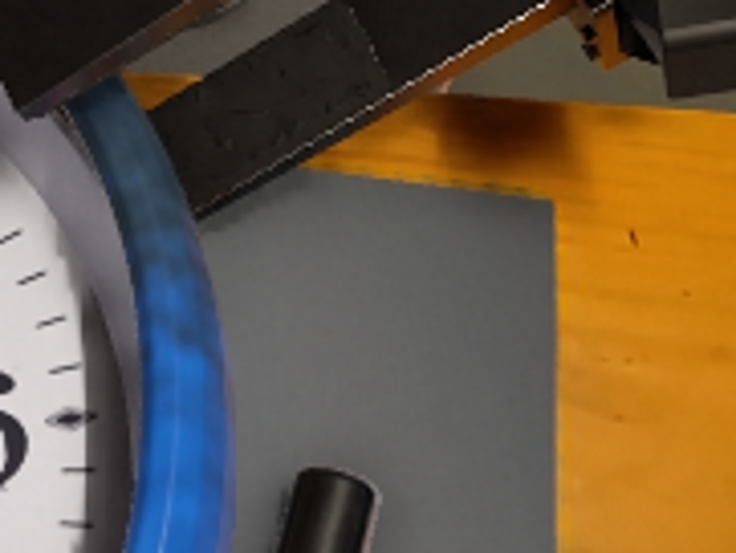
1. Depth comparison between point x=465, y=298 and point x=266, y=26: which is farther?
point x=266, y=26
2. Please tell me the depth of point x=46, y=10 as seen from the camera.
23.9 centimetres
3. Now find how far point x=465, y=298 is from point x=420, y=359.
1.8 centimetres
4. depth of point x=355, y=241
35.5 centimetres
5. What is the distance between the camera and point x=725, y=10?
24.0 centimetres
6. What's the distance from my viewpoint to point x=420, y=359?
34.4 centimetres
7. what's the real distance point x=266, y=26 to point x=46, y=10
96.5 centimetres
